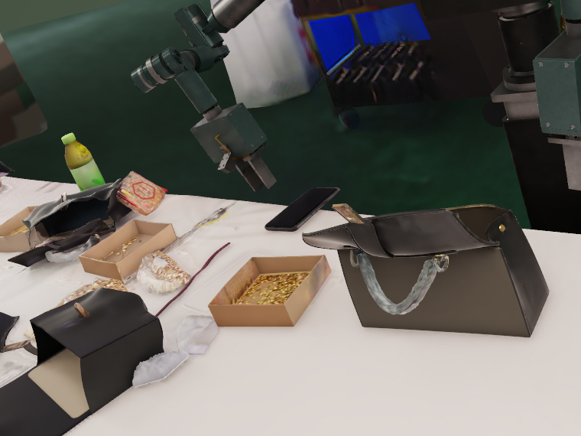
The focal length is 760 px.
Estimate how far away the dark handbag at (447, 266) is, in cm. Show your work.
Real span ~ 26.5 cm
Edge pixels: (339, 260), (542, 273)
Span in the image = sqrt((542 - 339)**2 + (273 - 260)**2) = 203 px
Distance from the camera = focal length * real span / span in the image = 760 * 26.5 / 203 = 99.2 cm
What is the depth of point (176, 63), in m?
1.38
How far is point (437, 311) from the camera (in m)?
0.99
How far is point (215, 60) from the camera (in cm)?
170.8
